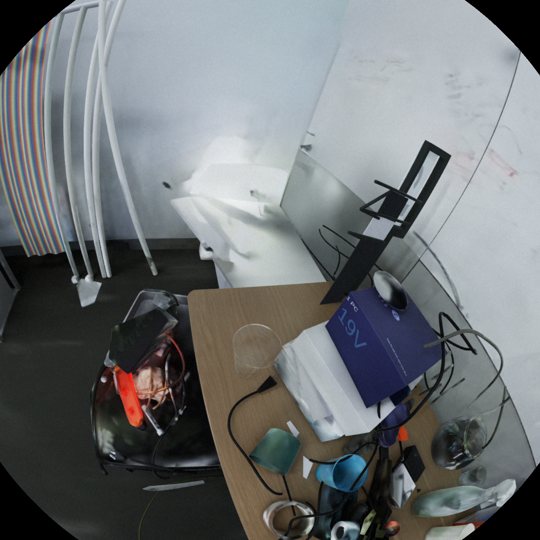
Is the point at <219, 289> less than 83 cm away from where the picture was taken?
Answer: Yes
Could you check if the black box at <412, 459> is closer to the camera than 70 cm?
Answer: Yes
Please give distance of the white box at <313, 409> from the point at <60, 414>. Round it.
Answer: 113 cm
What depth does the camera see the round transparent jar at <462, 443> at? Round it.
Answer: Roughly 30 cm.
